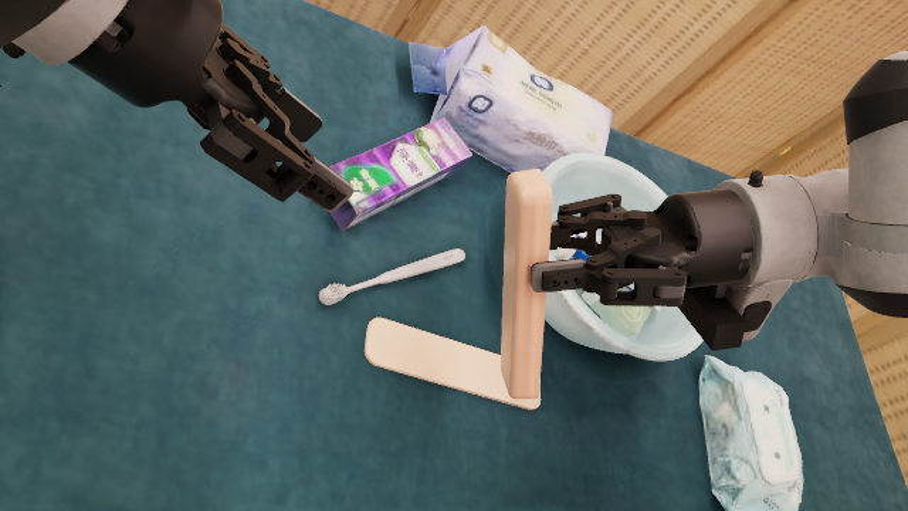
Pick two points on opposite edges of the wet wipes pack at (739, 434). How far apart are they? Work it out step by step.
Actual size ≈ 10.7 cm
Edges: (705, 439), (792, 427)
Size in the image = √((792 - 705)² + (439 - 427)²) = 88 px
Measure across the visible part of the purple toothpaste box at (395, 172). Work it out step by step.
Actual size ≈ 6.3 cm
Edges: (381, 144), (408, 197)
Size in the image = √((408 - 381)² + (197 - 144)²) = 59 px
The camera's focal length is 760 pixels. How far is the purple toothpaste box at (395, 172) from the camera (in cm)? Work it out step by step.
Depth = focal length · actual size / size in the image = 760 · 6.3 / 59 = 81.2 cm
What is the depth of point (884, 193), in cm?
50.7
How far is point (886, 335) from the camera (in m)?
1.478
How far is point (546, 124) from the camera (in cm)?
89.2
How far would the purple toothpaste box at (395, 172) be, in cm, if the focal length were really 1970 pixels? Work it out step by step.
Depth = focal length · actual size / size in the image = 1970 · 6.3 / 59 = 210.4 cm
